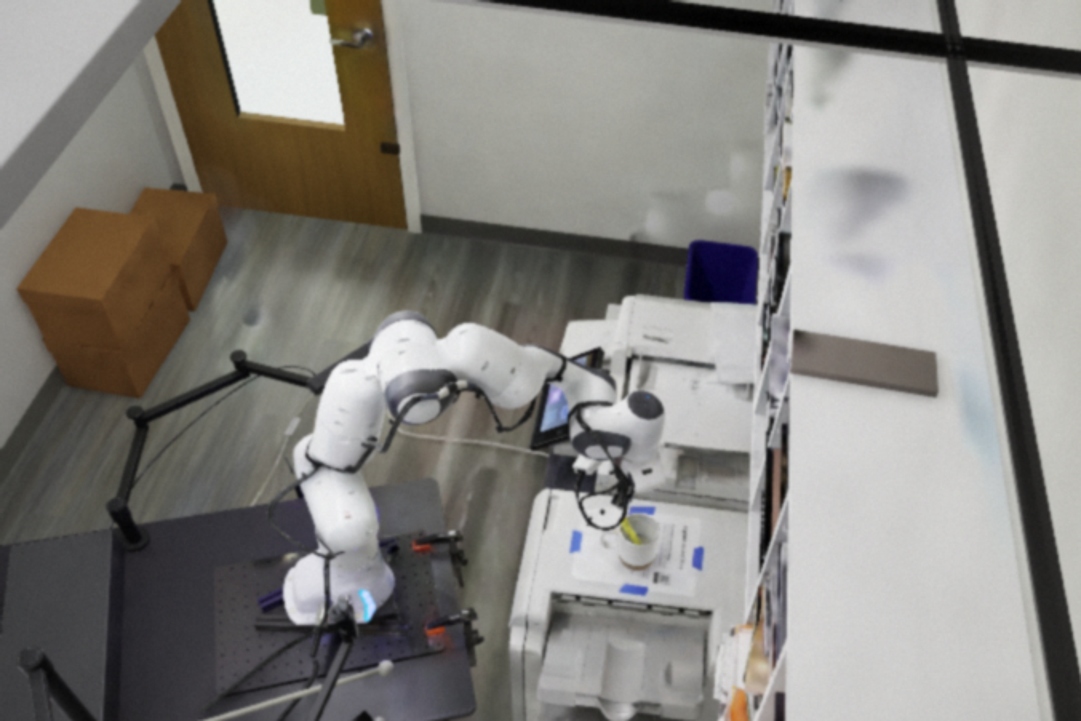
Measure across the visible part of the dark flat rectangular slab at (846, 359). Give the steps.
Actual size ≈ 22.9 cm
Edges: (791, 350), (936, 375)
Size in pixels = √((936 - 791)² + (375 - 350)²) = 147 px
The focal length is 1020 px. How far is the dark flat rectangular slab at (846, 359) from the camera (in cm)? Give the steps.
Distance from the camera = focal length × actual size / size in pixels = 1020 × 22.9 / 147 = 158.9 cm
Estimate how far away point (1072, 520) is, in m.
1.24
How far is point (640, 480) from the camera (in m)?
1.97
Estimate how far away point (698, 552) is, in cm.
233.9
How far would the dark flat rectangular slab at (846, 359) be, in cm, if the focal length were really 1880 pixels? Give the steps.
Distance from the camera = focal length × actual size / size in pixels = 1880 × 22.9 / 147 = 292.9 cm
